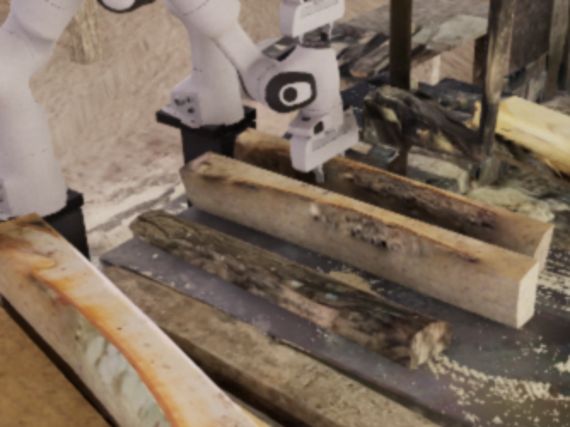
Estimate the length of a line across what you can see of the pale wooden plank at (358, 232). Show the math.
Actual size ≈ 12.9 cm
Endpoints: (348, 264), (368, 205)
Size in the image = √((368 − 348)² + (264 − 205)²) = 62 px
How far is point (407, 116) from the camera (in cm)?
208.1
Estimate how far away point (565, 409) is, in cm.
165.6
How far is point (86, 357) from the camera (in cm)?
141.1
